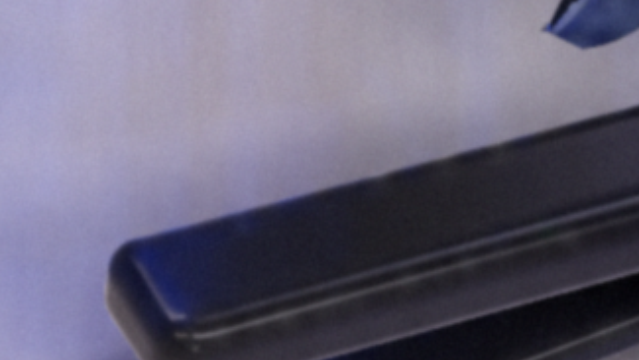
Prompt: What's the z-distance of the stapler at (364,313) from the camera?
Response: Approximately 60 cm.

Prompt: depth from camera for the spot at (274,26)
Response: Approximately 67 cm.

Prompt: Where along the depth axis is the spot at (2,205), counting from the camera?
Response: Approximately 65 cm.

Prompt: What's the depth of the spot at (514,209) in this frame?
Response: Approximately 61 cm.

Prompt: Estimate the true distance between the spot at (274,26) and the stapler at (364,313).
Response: Approximately 9 cm.

